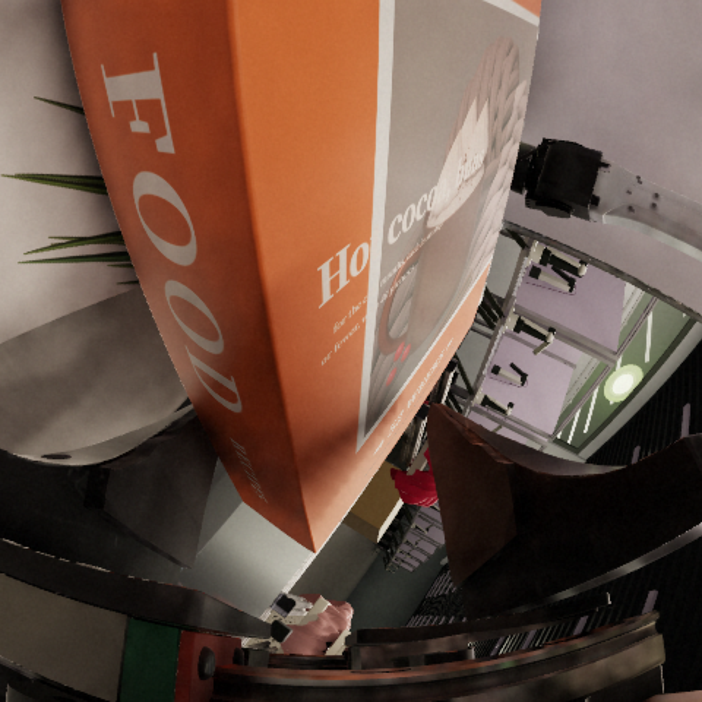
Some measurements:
In this wrist-cam shot, is the surface at 470,69 on the left or the right side of the fingers? Answer: right
What's the left-right separation from the fingertips to the surface at 163,363? [cm] No need to be exact. Leave out the unit. Count right as positive. Answer: -6
How far forward must the end effector still travel before its fingertips draw even with the surface at 465,126? [cm] No need to be exact. Leave out the unit. Answer: 2
Is the target, the surface at 465,126, left or right of where the fingers are? Answer: right
How far to go forward till I'm level with the surface at 470,69? [cm] No need to be exact. Leave out the unit. Answer: 2
